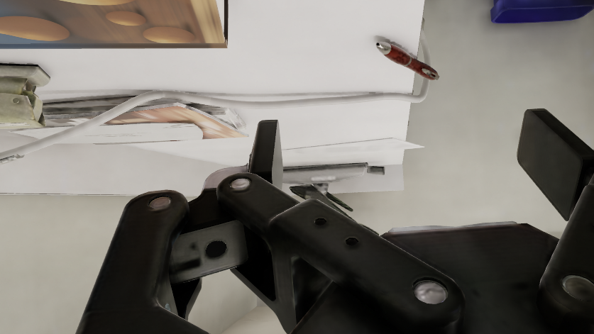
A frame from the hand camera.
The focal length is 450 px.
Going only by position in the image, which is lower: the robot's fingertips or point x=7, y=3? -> the robot's fingertips
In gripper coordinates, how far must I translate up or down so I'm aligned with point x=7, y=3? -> 37mm up
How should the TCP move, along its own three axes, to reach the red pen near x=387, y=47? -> 32mm to the right, 31mm down and 206mm forward
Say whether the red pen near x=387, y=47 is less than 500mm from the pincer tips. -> yes
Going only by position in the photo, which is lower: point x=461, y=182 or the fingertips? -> point x=461, y=182
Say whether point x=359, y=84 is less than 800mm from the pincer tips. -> yes
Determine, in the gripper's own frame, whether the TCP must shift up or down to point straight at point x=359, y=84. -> down
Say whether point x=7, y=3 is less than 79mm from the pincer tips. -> no
